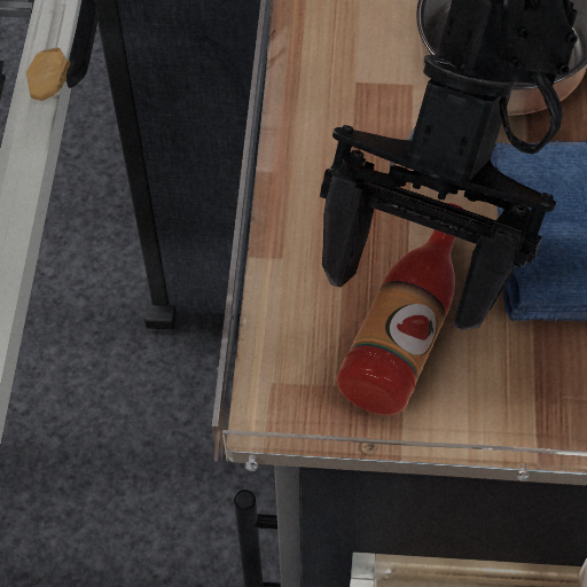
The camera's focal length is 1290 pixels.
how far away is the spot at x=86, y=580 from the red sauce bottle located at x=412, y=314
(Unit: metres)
0.69 meters
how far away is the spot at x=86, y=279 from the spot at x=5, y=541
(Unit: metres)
0.29 meters
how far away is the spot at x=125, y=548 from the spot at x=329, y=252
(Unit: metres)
0.68 meters
